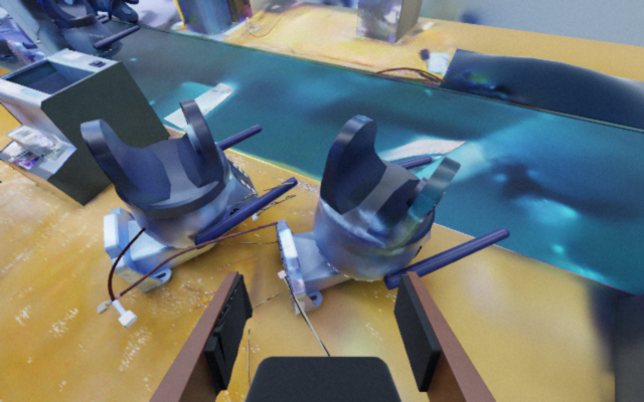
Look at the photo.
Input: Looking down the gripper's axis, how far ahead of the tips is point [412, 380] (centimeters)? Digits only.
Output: 5.3
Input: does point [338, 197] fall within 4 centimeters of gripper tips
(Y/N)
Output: N.
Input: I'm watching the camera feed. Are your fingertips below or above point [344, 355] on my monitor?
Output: Above.
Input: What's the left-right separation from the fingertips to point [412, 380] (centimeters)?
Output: 9.0 to the right
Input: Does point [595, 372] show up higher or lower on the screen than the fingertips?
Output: Lower.
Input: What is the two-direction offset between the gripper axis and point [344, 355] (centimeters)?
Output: 2.4 to the right / 16.6 down
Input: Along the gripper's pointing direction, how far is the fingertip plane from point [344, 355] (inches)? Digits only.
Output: 2.9
